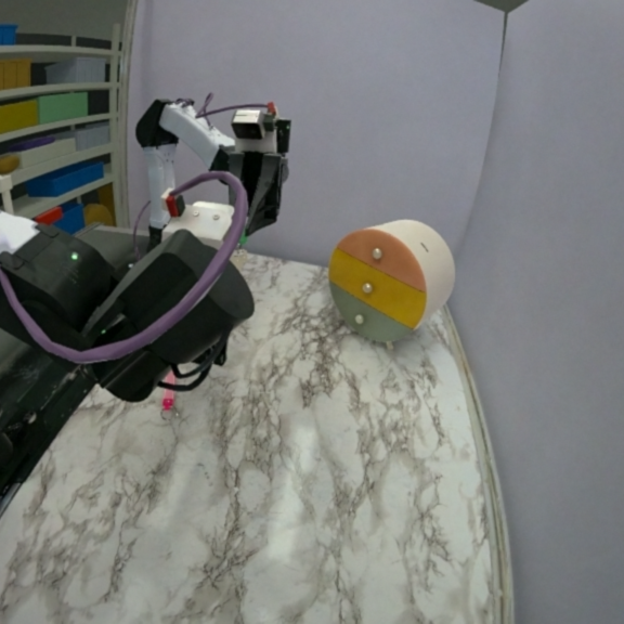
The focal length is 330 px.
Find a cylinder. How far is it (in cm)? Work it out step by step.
Pixel: (382, 268)
Opposite edges: (351, 233), (427, 318)
Apparent size = √((427 - 351)² + (318 - 233)²) = 114 px
Real size ≈ 22.9 cm
Depth = focal length · real size / apparent size = 330 · 22.9 / 114 = 66.3 cm
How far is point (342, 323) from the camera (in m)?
0.78
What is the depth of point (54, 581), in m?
0.25
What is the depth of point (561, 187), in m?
0.41
